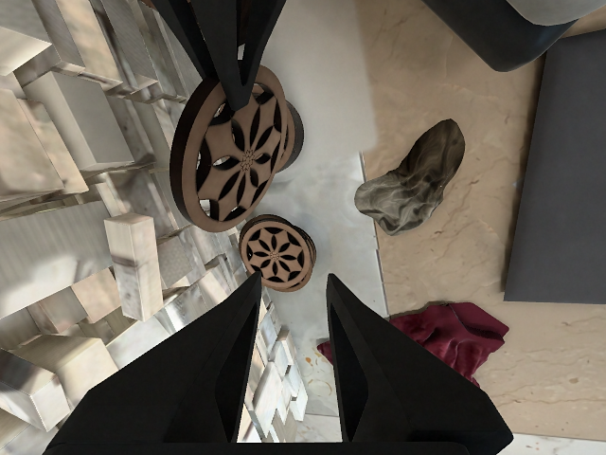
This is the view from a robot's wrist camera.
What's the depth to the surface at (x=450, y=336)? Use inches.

about 17.2 in

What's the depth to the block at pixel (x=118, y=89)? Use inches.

about 10.5 in

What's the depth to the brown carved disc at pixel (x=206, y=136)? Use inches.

about 5.3 in

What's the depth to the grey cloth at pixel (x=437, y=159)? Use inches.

about 14.3 in

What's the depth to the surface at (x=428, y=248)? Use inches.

about 16.8 in

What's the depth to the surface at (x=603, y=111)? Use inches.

about 11.2 in

